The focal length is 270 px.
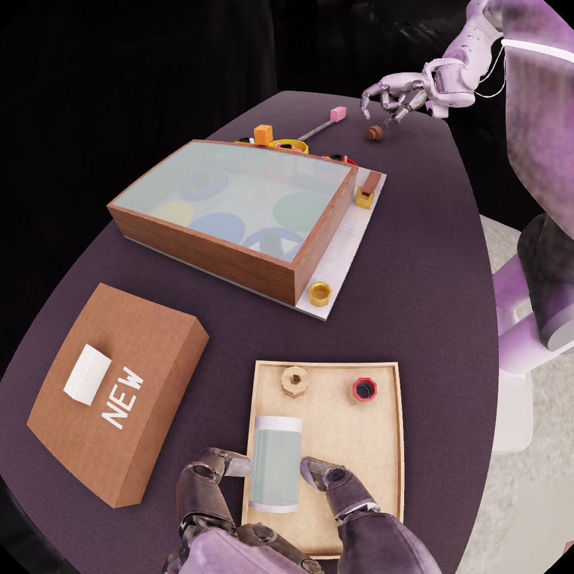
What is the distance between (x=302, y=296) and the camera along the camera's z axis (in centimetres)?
26.2

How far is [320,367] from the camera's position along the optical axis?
0.717 ft

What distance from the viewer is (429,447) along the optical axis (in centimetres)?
17.6

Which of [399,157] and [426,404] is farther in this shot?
[399,157]

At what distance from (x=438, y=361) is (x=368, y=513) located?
6.94 inches

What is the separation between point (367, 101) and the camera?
0.44 meters

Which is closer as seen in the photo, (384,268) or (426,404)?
(426,404)

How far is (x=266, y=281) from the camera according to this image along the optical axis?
243 millimetres

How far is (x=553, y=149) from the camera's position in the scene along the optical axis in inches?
5.85

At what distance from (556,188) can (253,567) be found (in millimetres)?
377

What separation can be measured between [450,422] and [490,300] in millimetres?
161

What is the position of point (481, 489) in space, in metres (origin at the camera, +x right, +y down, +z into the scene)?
(0.175, 0.182, 0.142)

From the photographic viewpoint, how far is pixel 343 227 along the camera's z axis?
31.7 centimetres

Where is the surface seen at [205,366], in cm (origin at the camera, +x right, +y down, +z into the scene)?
(-7.5, 7.3, 22.9)

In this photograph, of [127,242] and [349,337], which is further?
[127,242]

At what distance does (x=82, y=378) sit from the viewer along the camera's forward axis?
0.16 metres

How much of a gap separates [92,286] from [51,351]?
10.4cm
